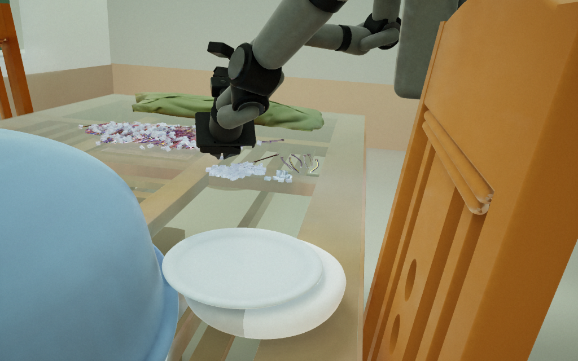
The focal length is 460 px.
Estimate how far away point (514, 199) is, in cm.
19.0
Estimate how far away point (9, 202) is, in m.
0.309
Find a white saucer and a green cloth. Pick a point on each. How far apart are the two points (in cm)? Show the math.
White saucer: pixel (219, 276), depth ≈ 41.3 cm
Green cloth: pixel (171, 104), depth ≈ 130.9 cm
Gap across the image ≈ 40.6 cm
Depth gap = 130.9 − 41.3 = 89.6 cm
Total distance = √(gap across the image² + depth gap²) = √(40.6² + 89.6²) = 98.4 cm
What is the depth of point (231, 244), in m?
0.475
